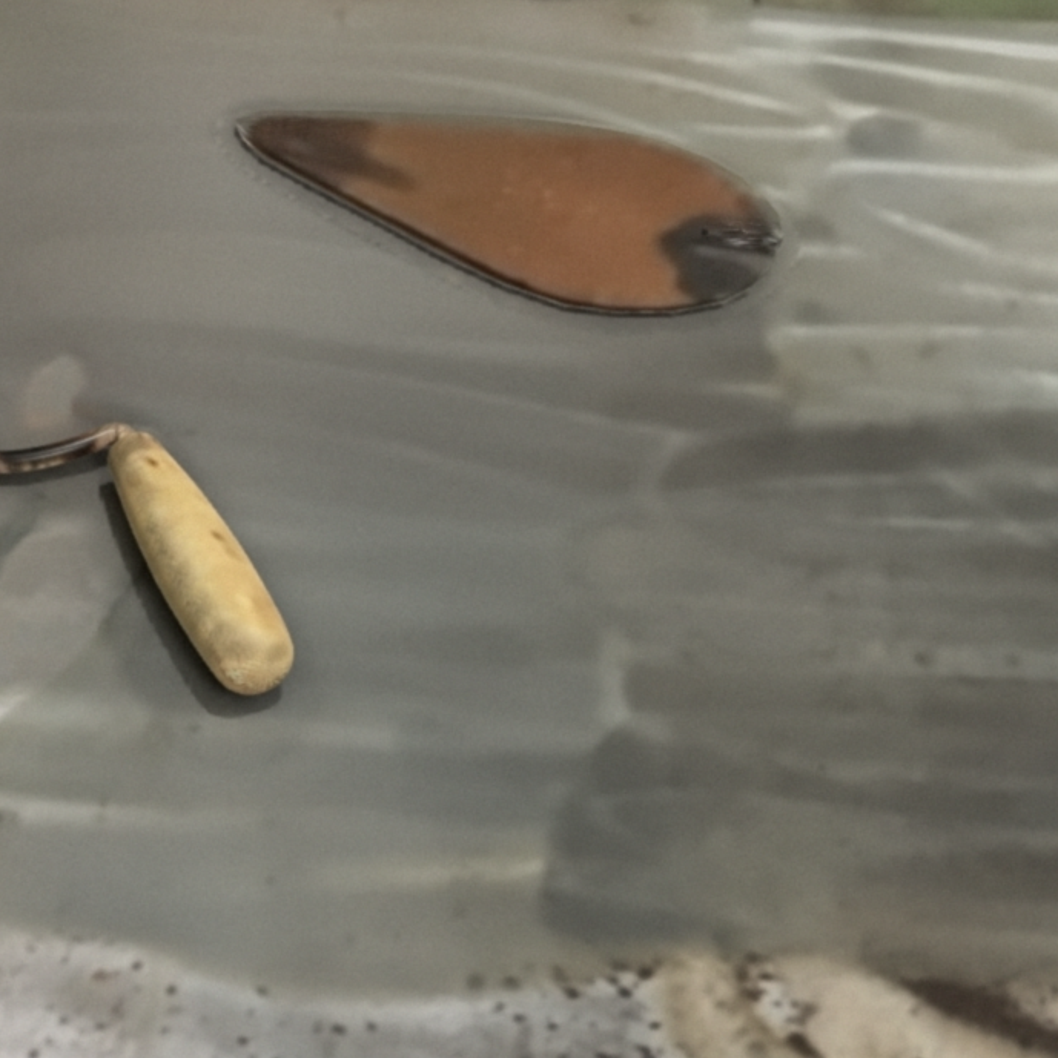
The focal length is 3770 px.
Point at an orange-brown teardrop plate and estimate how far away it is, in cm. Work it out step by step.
Pixel: (467, 203)
Opposite edges: (287, 172), (779, 246)
Apparent span = √((779 - 287)² + (246 - 172)²) = 498 px
Actual span ≈ 20.9 cm
Depth = focal length × actual span / apparent span = 3770 × 20.9 / 498 = 158.2 cm
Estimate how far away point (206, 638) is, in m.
1.346
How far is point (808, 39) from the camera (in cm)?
169.5
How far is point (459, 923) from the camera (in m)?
1.282
